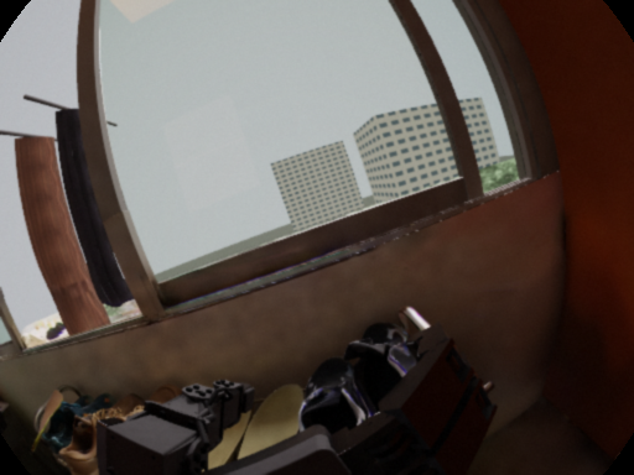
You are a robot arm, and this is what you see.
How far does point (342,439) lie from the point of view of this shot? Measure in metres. 0.077m
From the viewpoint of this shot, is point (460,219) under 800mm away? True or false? true
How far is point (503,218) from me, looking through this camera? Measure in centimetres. 46.9cm
